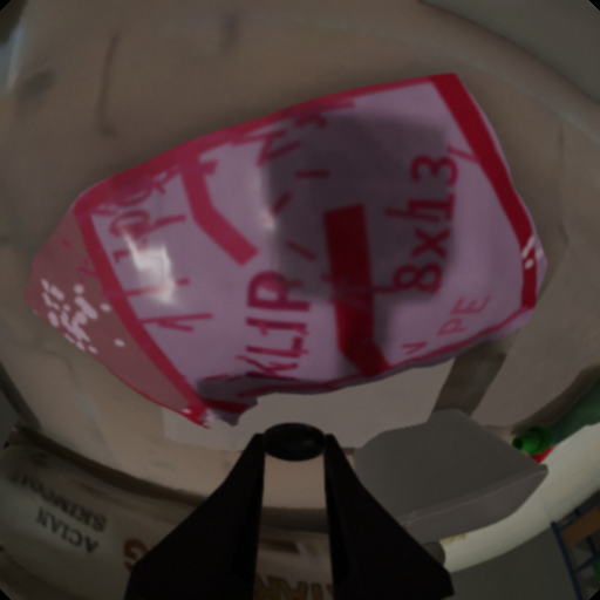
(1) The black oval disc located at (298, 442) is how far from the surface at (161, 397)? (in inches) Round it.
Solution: Approximately 2 inches
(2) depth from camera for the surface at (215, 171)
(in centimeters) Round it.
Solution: Approximately 6 centimeters
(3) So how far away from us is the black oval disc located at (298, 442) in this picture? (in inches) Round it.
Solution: Approximately 4 inches
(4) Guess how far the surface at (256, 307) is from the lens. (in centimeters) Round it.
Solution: Approximately 8 centimeters
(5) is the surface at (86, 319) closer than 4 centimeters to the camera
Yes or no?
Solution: No
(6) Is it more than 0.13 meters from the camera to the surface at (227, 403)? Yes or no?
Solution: No
